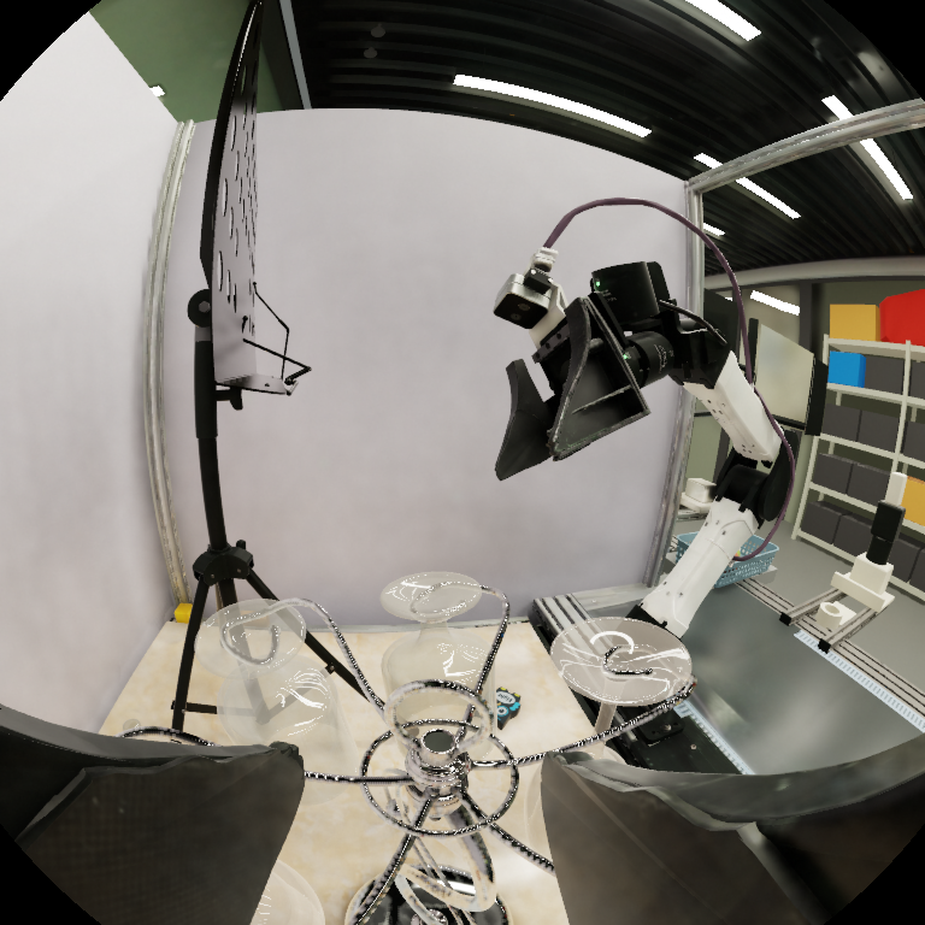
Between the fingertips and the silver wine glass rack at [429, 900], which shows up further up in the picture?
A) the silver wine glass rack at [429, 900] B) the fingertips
B
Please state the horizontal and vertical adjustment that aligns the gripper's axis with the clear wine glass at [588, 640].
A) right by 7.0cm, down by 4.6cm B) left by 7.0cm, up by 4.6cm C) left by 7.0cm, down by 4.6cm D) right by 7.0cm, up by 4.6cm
A
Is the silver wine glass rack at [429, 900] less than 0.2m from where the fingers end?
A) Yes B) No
B
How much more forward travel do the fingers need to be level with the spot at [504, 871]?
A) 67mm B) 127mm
B
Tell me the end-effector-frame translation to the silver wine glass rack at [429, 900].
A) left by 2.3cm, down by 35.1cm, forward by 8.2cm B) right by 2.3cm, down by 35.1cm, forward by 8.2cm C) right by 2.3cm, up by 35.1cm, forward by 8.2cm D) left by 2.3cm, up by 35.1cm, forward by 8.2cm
A
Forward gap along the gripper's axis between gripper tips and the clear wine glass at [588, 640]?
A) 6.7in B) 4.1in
B
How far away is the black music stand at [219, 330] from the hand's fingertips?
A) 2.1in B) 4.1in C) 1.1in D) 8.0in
D
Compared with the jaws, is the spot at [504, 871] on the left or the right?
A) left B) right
B
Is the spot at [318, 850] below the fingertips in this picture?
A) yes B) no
A
